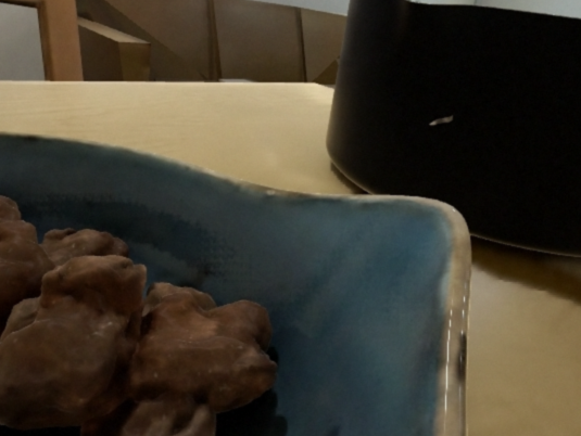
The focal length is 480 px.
**Question:** What is the distance between the camera and the point at (x=384, y=222) in inches? Just the number.
**Answer:** 4.1

**Question:** Which is closest to the camera between the point at (x=289, y=180) and the point at (x=212, y=120)?
**Answer:** point at (x=289, y=180)

**Question:** Camera distance of the point at (x=575, y=142) in inches? Just the number.
**Answer:** 7.0

**Question:** What's the camera depth reading for the point at (x=508, y=163) in inches? Just the number.
**Answer:** 7.4

**Question:** How far are the point at (x=575, y=142) and the point at (x=384, y=222) from each other in inches? Just the number.
**Answer:** 4.6

**Question:** What's the 3D distance the point at (x=212, y=120) to the point at (x=441, y=187) in inches? Just the number.
**Answer:** 7.2

